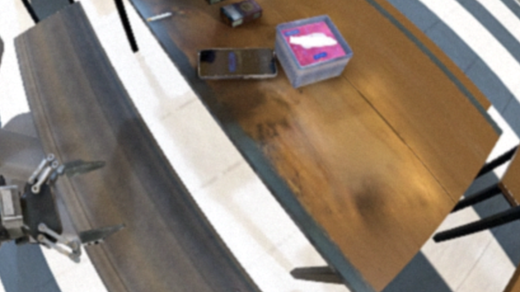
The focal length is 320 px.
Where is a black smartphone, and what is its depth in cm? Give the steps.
Location: (248, 65)
Opposite edges: (198, 64), (275, 64)
Size in pixels = 275 - 198 = 77 px
Actual size ≈ 17.4 cm
Distance from the camera = focal length · actual size / size in pixels = 320 · 17.4 / 77 = 72.3 cm
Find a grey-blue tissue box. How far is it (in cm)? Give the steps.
Location: (329, 69)
Opposite edges: (278, 58), (344, 40)
Size in pixels = √((344 - 278)² + (58 - 40)²) = 68 px
Actual size ≈ 15.5 cm
Distance from the camera = focal length · actual size / size in pixels = 320 · 15.5 / 68 = 72.9 cm
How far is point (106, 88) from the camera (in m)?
1.026
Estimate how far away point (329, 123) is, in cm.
65.4
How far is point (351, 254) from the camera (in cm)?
52.5
